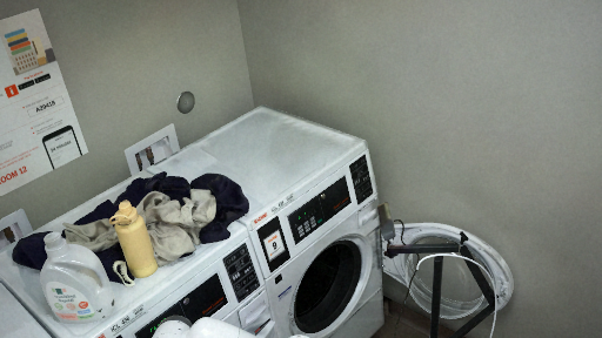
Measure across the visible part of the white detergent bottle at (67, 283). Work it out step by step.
Actual span ≈ 18.4 cm
Opposite edges: (43, 291), (105, 271)
Span in the image = sqrt((105 - 43)^2 + (291 - 271)^2) = 65 px
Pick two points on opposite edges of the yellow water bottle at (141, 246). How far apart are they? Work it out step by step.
Actual span ≈ 9.0 cm
Opposite edges: (123, 253), (151, 243)
Span in the image = sqrt((151 - 123)^2 + (253 - 243)^2) = 30 px
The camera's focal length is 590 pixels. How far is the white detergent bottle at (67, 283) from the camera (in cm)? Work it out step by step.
Distance from the camera = focal length * actual span / span in the image = 590 * 18.4 / 65 = 167.0 cm
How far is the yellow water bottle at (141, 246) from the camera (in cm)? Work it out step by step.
Distance from the camera = focal length * actual span / span in the image = 590 * 9.0 / 30 = 177.0 cm
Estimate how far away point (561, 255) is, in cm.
221.8
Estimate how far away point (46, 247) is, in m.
1.643
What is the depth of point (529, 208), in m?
2.213
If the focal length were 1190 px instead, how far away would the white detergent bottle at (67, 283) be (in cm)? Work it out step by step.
Distance from the camera = focal length * actual span / span in the image = 1190 * 18.4 / 65 = 336.9 cm
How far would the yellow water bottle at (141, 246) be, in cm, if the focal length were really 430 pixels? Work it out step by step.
Distance from the camera = focal length * actual span / span in the image = 430 * 9.0 / 30 = 129.0 cm
